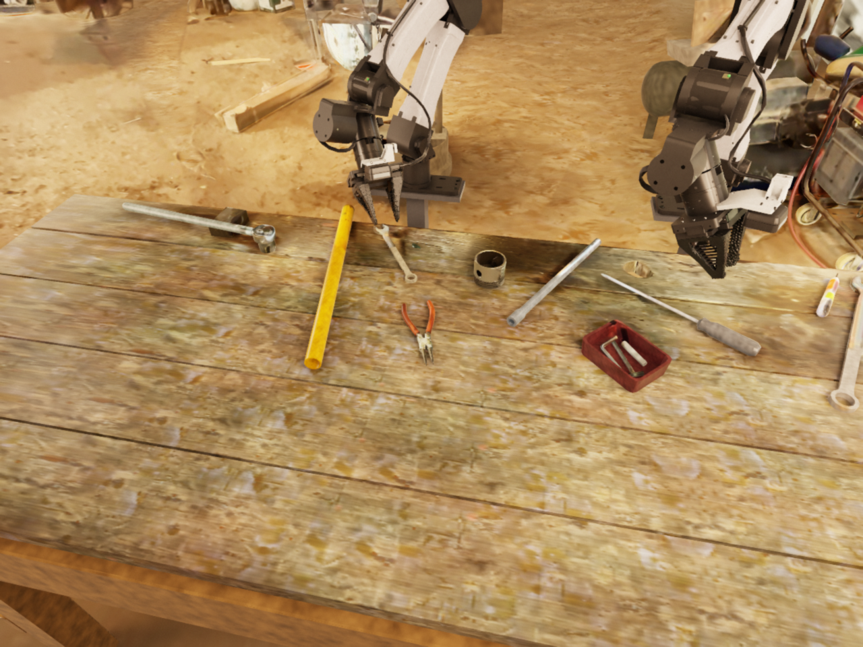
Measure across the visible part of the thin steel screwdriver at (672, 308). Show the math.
True size: about 27.1 cm
Opposite edges: (602, 273), (758, 351)
Size in the image = sqrt((758 - 602)^2 + (351 - 273)^2) = 174 px
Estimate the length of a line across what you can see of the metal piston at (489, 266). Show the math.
True size: about 7.1 cm
Opposite edges: (488, 289), (490, 250)
Size in the image = sqrt((490 - 488)^2 + (289 - 250)^2) = 39 px
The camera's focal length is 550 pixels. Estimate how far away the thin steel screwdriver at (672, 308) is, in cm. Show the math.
Depth = focal length * true size / size in the image = 550 * 27.1 / 174 = 85.7 cm
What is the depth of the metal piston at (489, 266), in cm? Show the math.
Depth = focal length * true size / size in the image = 550 * 7.1 / 39 = 100.1 cm
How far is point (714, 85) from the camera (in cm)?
67.8
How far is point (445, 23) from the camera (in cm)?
106.4
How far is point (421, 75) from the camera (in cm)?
109.9
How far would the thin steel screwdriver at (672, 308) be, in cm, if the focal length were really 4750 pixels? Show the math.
Depth = focal length * true size / size in the image = 4750 * 27.1 / 174 = 739.8 cm
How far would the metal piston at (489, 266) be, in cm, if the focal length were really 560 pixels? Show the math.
Depth = focal length * true size / size in the image = 560 * 7.1 / 39 = 101.9 cm
